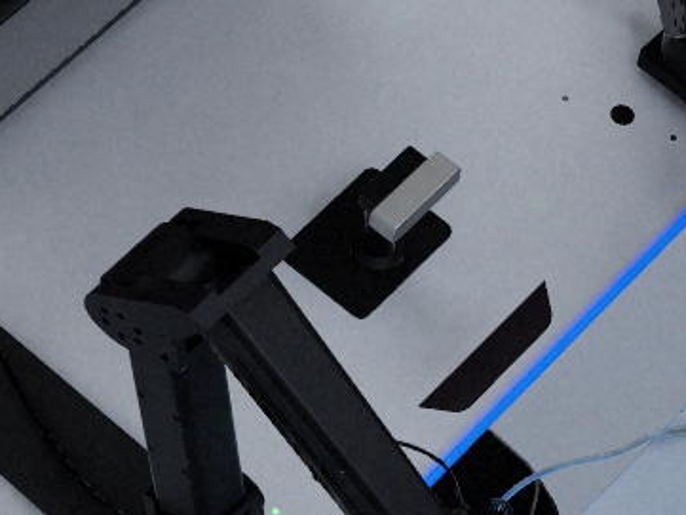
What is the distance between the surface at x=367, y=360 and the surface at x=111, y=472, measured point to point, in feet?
0.7 ft
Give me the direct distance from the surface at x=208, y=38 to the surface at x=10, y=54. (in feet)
0.9 ft
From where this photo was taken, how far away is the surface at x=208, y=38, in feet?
8.1 ft
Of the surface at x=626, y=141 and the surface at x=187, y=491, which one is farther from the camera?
the surface at x=626, y=141
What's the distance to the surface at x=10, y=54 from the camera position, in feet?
7.4 ft
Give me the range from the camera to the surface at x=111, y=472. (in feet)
7.4 ft
